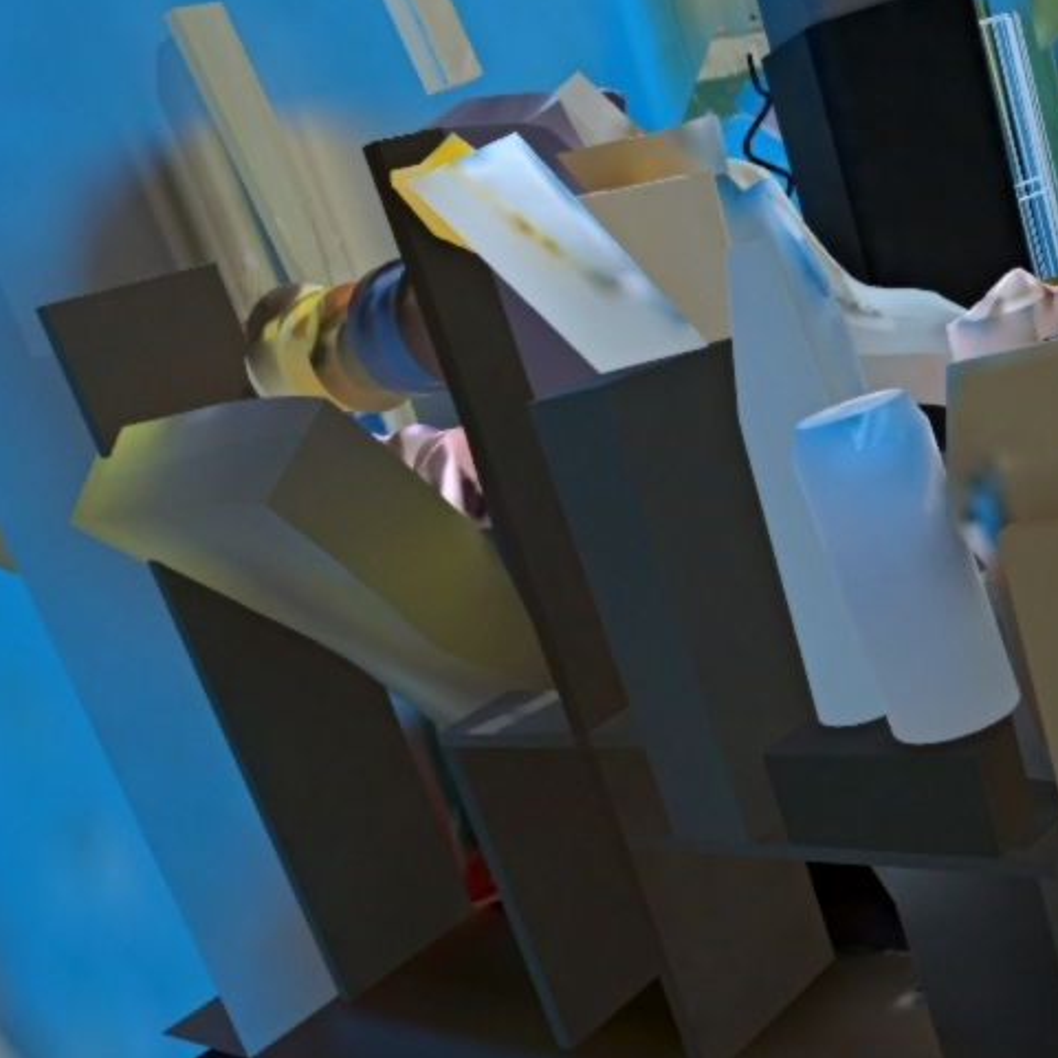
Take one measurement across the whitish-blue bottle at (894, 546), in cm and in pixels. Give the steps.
Real size ≈ 21.7 cm
Opposite edges: (846, 400), (958, 736)
Size in pixels = √((958 − 846)² + (736 − 400)²) = 354 px
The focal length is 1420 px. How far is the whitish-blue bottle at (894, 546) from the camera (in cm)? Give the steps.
Distance from the camera = focal length × real size / size in pixels = 1420 × 21.7 / 354 = 87.0 cm
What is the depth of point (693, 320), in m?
0.969
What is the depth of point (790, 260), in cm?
91.5
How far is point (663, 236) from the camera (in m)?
0.954
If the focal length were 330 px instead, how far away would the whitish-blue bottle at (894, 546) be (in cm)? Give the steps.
Distance from the camera = focal length × real size / size in pixels = 330 × 21.7 / 354 = 20.2 cm
